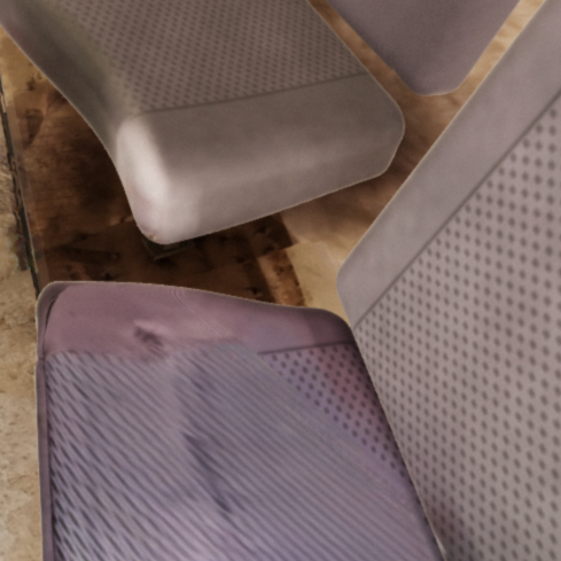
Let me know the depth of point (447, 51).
Roughly 95.2 cm.
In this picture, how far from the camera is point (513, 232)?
The depth is 57.1 cm.
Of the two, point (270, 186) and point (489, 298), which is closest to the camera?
Looks like point (489, 298).
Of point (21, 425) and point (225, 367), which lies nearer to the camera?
Point (225, 367) is nearer.
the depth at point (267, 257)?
Around 116.6 cm.
